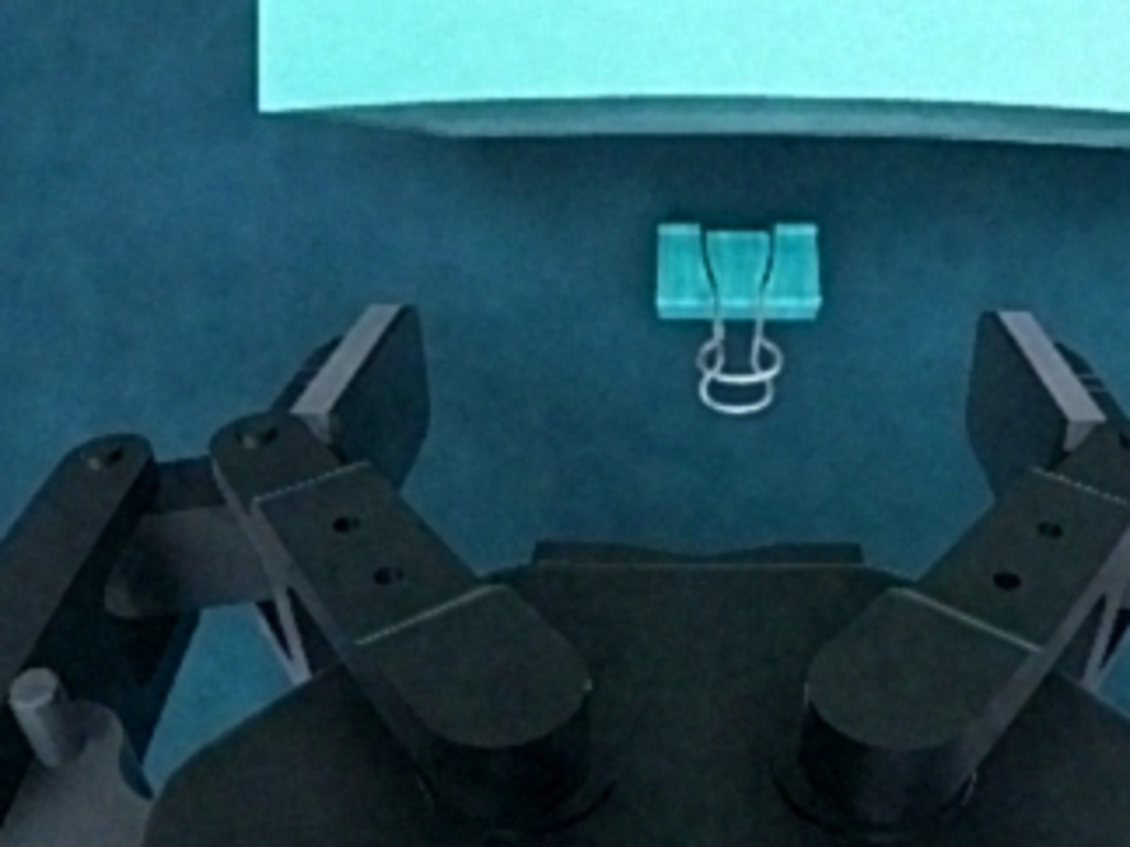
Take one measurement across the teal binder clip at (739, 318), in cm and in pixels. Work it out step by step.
Real span ≈ 3.1 cm
Opposite edges: (661, 318), (814, 318)
Span in the image = 814 − 661 = 153 px
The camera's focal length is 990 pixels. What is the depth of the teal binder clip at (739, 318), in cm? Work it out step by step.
Depth = focal length × real span ÷ span in the image = 990 × 3.1 ÷ 153 = 20.1 cm
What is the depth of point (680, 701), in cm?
7.2
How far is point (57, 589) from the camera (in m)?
0.08
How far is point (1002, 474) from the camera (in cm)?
13.3
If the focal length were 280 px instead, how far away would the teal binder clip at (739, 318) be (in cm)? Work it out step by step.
Depth = focal length × real span ÷ span in the image = 280 × 3.1 ÷ 153 = 5.7 cm
